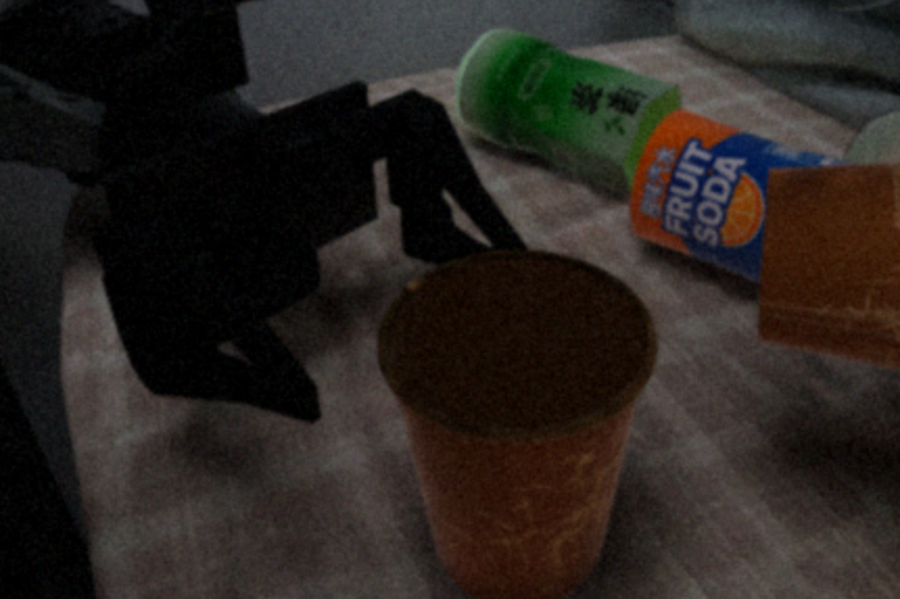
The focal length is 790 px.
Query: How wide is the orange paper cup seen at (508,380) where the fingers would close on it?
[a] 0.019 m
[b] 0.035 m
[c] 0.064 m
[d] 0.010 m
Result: c
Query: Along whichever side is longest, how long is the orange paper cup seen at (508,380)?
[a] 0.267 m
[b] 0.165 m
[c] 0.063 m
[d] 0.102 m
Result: d
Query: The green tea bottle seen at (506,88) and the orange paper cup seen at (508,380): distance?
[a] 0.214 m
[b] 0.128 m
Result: a
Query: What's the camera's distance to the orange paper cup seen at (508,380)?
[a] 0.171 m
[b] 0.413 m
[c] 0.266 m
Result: c
